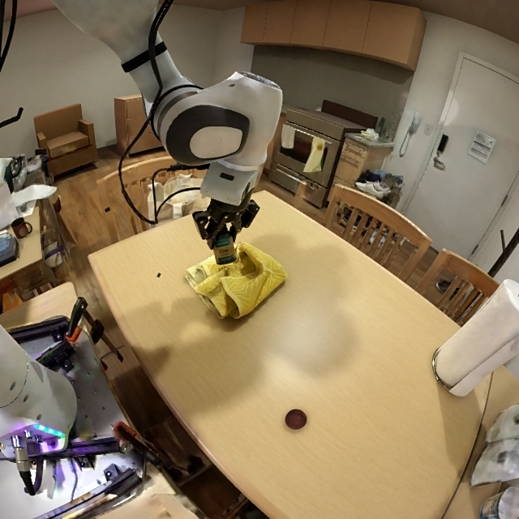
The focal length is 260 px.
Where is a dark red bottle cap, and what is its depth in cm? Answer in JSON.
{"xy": [293, 420], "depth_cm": 41.6}
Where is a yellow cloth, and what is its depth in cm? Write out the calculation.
Pixel: (249, 278)
Opposite edges: (204, 303), (261, 251)
Apparent span = √((261 - 204)² + (303 - 251)²) = 77 px
Actual span ≈ 19.8 cm
Distance = focal length × actual span / apparent span = 260 × 19.8 / 77 = 66.9 cm
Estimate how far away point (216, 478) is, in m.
0.810
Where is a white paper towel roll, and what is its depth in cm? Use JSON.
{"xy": [465, 362], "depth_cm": 42.2}
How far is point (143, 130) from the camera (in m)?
0.285
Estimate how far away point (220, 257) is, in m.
0.539
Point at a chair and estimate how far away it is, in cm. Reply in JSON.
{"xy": [422, 241], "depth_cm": 81.6}
